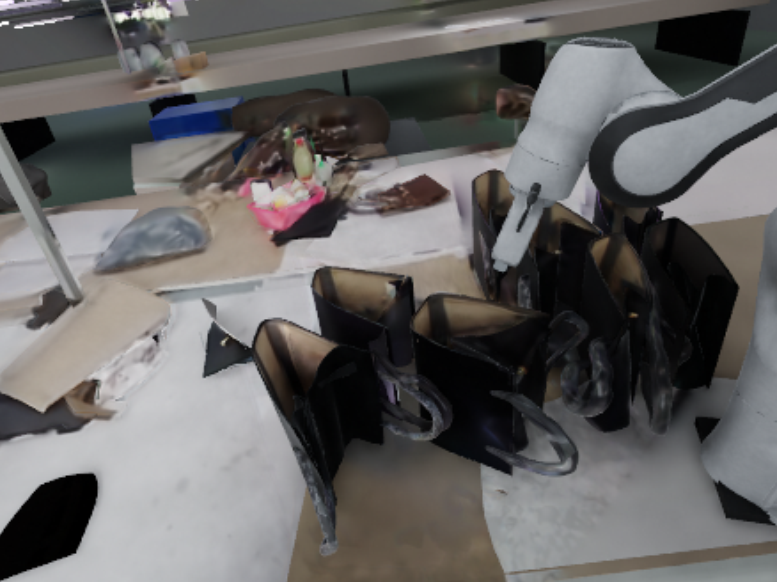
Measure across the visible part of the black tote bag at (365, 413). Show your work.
Physical size ≈ 20.5 cm
Edge pixels: (289, 440), (423, 393)
Size in the image = √((423 − 289)² + (440 − 393)²) = 142 px
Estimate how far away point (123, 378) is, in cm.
110.0
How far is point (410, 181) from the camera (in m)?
1.89
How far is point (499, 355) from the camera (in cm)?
76.5
